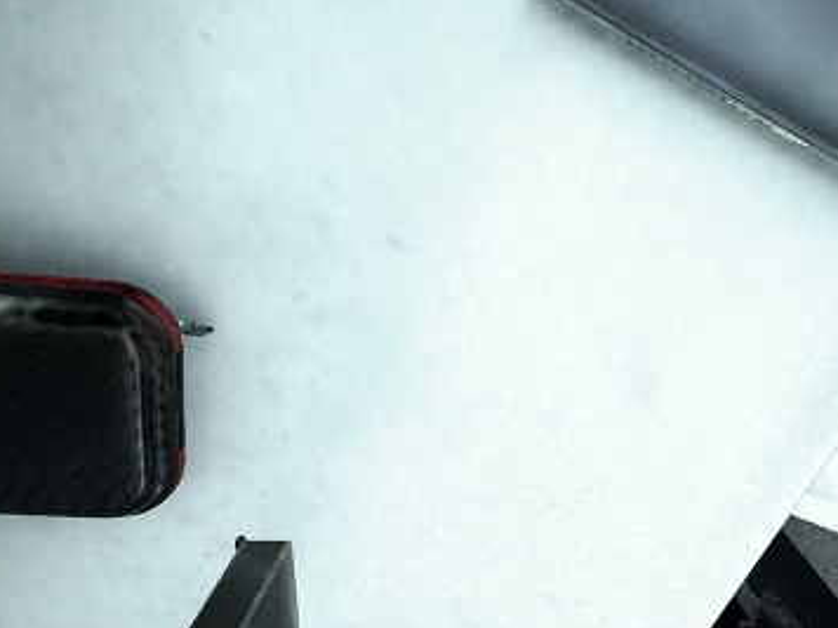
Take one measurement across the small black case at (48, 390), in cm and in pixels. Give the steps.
Actual span ≈ 7.0 cm
Endpoints: (39, 517), (58, 275)
Span in the image = √((58 - 39)² + (517 - 275)²) = 243 px
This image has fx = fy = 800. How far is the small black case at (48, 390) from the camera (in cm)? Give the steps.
Distance from the camera = focal length × actual span / span in the image = 800 × 7.0 / 243 = 23.0 cm
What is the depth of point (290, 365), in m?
0.256
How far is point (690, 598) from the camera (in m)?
0.318
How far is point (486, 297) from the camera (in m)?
0.256
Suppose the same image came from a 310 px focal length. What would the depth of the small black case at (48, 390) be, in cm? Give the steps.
Distance from the camera = focal length × actual span / span in the image = 310 × 7.0 / 243 = 8.9 cm
